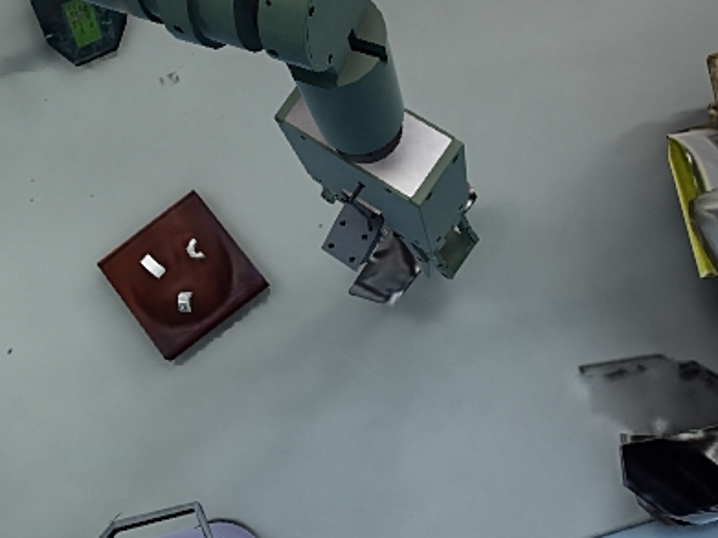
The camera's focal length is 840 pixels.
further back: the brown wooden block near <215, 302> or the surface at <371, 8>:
brown wooden block near <215, 302>
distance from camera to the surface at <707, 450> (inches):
23.7
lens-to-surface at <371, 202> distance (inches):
18.7
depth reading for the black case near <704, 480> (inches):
23.6
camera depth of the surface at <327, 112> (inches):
14.1
